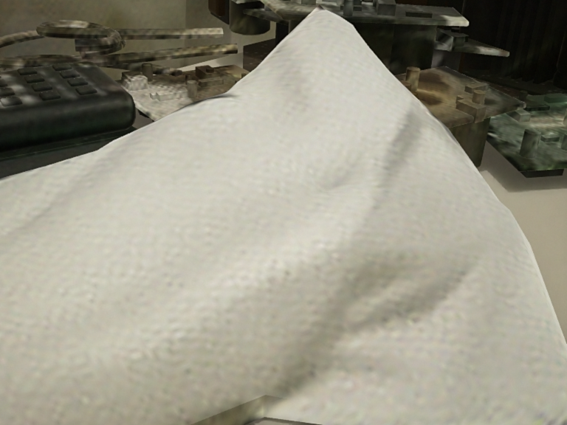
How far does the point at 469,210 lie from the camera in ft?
0.497

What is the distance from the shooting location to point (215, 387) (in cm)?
12.6

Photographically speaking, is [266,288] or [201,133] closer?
[266,288]

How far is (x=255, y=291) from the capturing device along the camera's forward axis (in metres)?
0.139

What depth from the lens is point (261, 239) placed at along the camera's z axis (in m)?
0.145

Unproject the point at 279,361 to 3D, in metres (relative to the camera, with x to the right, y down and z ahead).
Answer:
(-0.001, 0.029, 0.131)

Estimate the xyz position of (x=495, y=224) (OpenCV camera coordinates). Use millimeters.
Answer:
(47, 3, 150)

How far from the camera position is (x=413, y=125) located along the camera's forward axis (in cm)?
17.1

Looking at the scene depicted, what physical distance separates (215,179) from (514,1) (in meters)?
0.206

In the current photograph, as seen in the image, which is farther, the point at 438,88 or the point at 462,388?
the point at 438,88

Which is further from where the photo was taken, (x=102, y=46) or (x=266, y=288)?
(x=102, y=46)

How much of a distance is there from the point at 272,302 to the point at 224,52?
0.540 ft

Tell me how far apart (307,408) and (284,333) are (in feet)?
0.050

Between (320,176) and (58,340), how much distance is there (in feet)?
0.231

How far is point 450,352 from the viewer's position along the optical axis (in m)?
0.128

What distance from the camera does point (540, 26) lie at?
0.965ft

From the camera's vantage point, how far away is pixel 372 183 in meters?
0.158
